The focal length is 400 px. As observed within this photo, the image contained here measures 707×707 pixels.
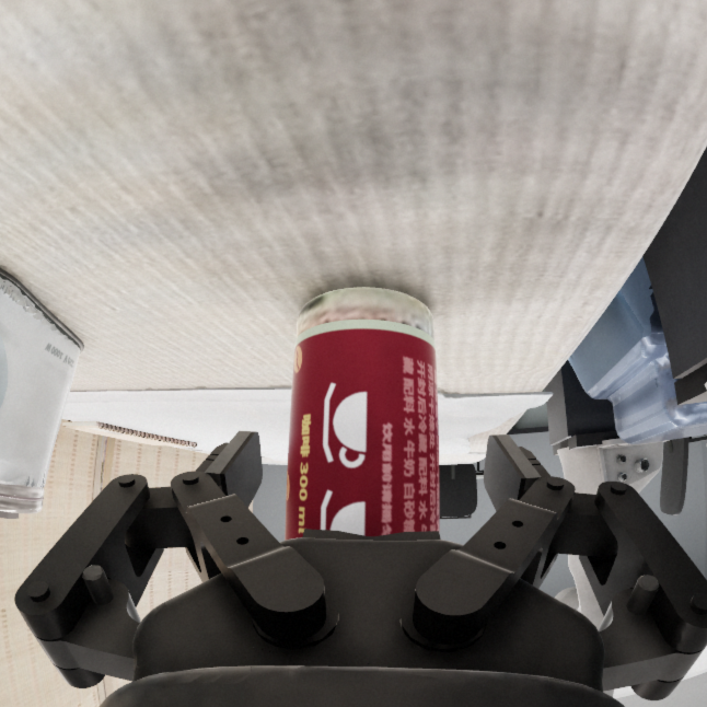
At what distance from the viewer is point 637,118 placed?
2.35 inches

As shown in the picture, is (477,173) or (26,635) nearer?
(477,173)

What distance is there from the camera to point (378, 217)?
102 millimetres

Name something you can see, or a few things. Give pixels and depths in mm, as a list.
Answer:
- red bottle (348, 381): 124 mm
- brown spiral notebook (130, 432): 564 mm

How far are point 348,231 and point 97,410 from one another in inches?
17.76

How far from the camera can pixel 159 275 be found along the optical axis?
0.131m

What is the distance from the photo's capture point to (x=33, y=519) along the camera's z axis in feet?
1.745

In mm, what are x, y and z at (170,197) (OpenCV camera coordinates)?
(-48, -41, 93)

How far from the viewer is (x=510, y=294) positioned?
14.0 cm

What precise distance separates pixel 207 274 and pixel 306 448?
0.068 m

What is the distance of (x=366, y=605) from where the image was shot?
62 millimetres

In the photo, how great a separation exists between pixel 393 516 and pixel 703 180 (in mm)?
283

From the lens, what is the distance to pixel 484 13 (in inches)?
1.83

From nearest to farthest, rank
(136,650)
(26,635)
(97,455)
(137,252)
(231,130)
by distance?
(136,650)
(231,130)
(137,252)
(26,635)
(97,455)

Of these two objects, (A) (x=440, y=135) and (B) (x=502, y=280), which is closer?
(A) (x=440, y=135)

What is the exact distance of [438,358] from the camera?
21.2 cm

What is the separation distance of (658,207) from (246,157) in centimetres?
10.8

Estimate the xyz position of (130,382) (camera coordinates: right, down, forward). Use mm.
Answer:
(-176, 23, 284)
